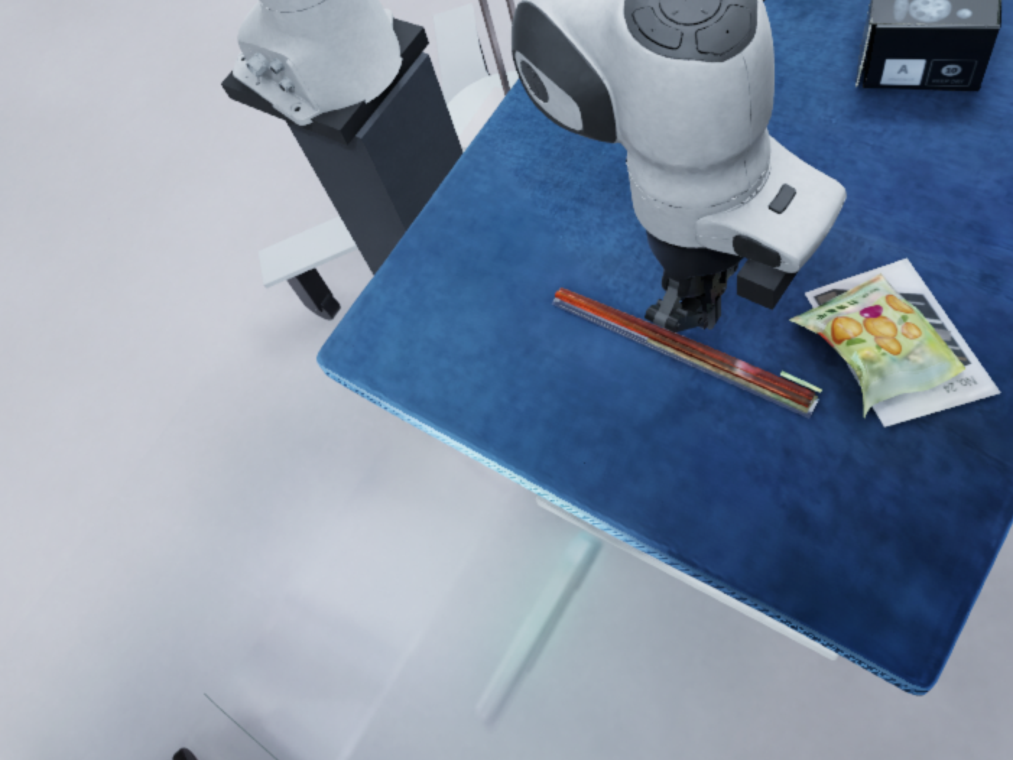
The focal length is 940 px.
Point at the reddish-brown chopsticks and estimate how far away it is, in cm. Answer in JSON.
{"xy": [805, 400], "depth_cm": 78.0}
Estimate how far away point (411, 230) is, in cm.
100.6
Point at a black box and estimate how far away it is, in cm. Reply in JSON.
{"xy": [944, 15], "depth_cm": 83.6}
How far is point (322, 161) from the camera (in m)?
1.228
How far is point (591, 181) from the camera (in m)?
0.966
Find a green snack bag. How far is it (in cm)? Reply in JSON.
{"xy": [883, 351], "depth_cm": 75.3}
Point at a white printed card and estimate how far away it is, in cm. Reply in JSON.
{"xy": [979, 383], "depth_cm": 75.1}
